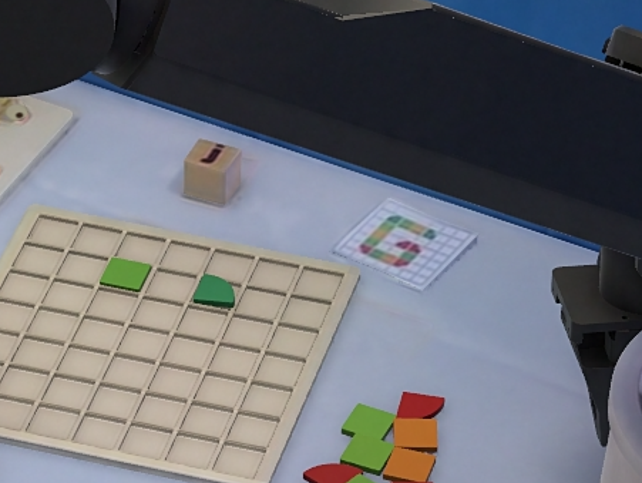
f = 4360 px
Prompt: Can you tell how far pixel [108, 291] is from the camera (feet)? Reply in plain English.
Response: Its depth is about 8.9 ft.

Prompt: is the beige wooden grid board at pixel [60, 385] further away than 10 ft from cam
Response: no

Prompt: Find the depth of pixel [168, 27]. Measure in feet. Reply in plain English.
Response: That's 6.6 ft.

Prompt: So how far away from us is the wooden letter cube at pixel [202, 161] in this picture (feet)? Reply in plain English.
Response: 9.1 ft.

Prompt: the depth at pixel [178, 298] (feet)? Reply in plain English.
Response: Close to 8.9 ft.

